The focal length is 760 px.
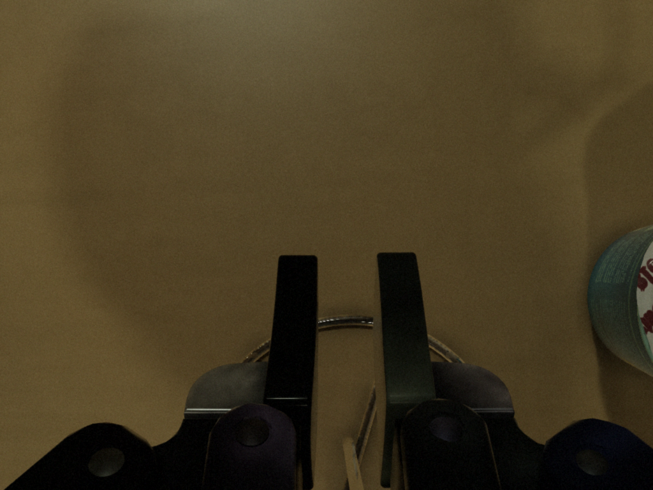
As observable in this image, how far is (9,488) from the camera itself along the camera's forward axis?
0.309 feet

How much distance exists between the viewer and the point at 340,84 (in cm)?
38.7

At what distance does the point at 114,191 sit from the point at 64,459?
0.986 ft

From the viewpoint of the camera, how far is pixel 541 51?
389 mm

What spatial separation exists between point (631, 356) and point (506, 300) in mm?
67

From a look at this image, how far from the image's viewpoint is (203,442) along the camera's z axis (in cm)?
10.7

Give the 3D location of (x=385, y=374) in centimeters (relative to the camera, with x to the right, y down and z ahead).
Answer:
(0.9, 2.0, 11.5)

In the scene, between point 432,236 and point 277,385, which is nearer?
point 277,385

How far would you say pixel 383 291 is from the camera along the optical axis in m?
0.13

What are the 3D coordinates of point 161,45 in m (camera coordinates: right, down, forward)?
(-0.084, -0.101, 0.386)

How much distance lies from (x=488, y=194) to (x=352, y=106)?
0.268 ft

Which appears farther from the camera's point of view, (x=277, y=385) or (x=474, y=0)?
(x=474, y=0)

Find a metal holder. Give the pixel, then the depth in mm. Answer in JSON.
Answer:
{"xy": [356, 483], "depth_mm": 295}

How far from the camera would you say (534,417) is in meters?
0.38

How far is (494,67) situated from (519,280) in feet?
0.36

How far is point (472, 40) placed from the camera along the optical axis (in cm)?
38.8

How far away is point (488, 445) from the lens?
10.0cm
